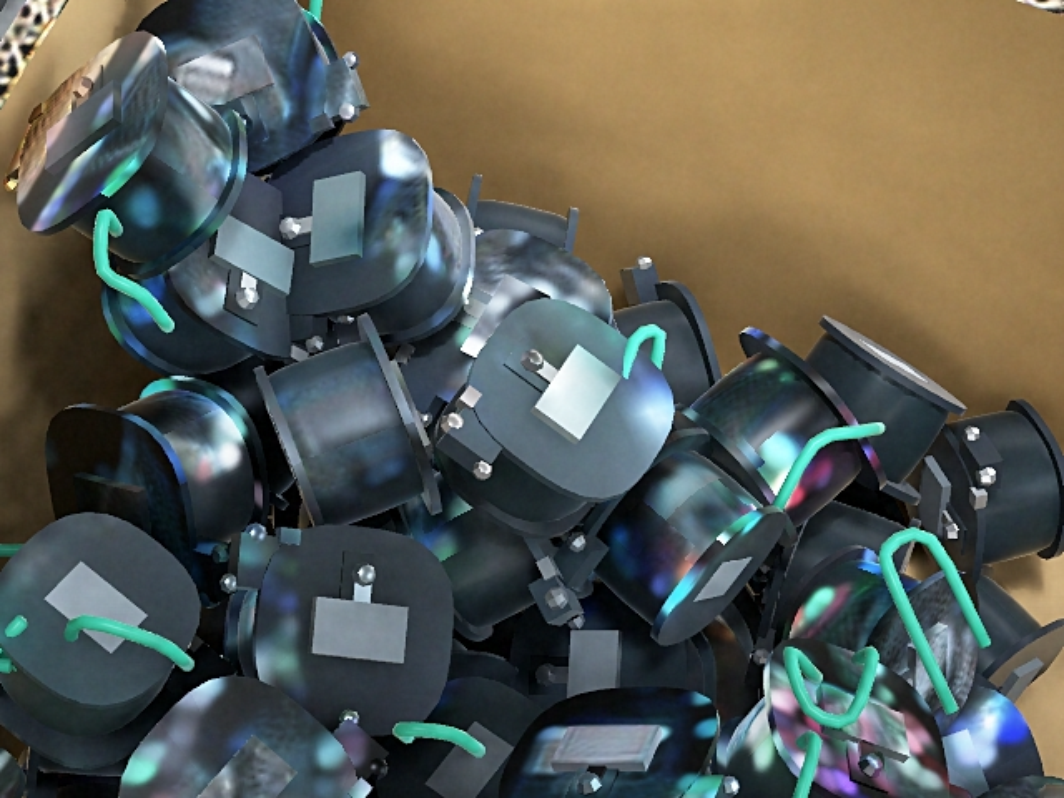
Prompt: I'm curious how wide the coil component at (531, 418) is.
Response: 3.5 cm

